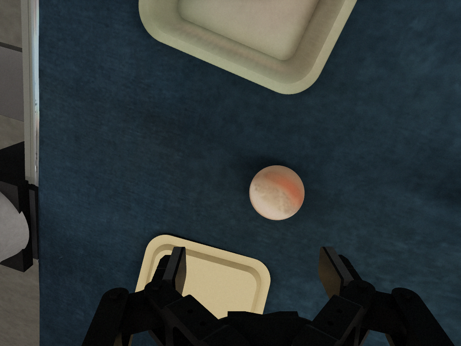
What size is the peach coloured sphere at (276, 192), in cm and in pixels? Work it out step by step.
Physical size ≈ 6.2 cm
Edge pixels: (276, 165), (276, 220)
Size in the image = 220 - 165 = 55 px
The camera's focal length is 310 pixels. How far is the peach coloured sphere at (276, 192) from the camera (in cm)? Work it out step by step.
Depth = focal length * physical size / size in the image = 310 * 6.2 / 55 = 34.9 cm
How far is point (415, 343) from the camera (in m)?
0.122
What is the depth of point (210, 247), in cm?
44.5
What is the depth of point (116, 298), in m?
0.142
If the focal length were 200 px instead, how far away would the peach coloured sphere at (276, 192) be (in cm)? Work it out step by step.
Depth = focal length * physical size / size in the image = 200 * 6.2 / 55 = 22.5 cm
